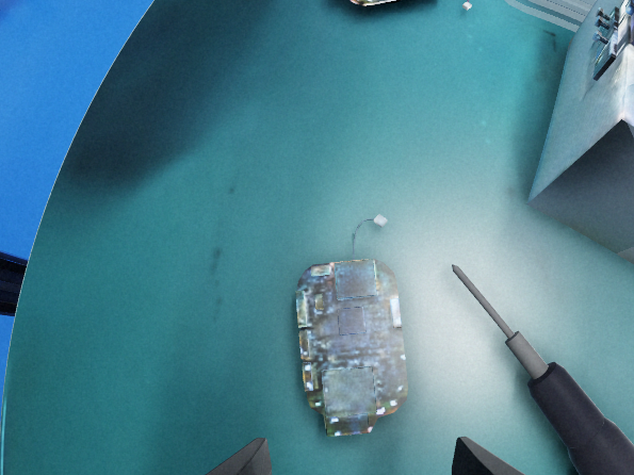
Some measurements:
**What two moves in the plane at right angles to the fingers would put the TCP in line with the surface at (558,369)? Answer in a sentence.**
The move is 78 millimetres to the right and 4 millimetres up.

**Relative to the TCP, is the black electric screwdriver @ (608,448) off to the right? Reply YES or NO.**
YES

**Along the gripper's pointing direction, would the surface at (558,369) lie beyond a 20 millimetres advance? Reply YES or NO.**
YES

